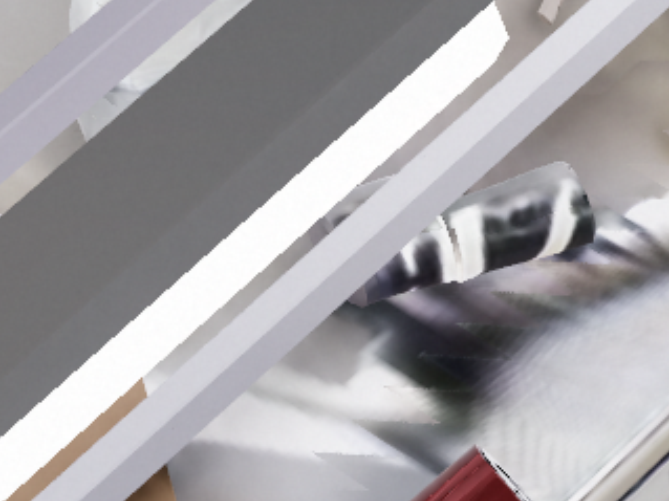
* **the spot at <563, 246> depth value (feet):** 7.4
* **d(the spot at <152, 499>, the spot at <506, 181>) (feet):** 0.9
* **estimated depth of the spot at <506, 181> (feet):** 7.4
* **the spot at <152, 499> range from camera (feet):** 6.7
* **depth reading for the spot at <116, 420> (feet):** 6.6
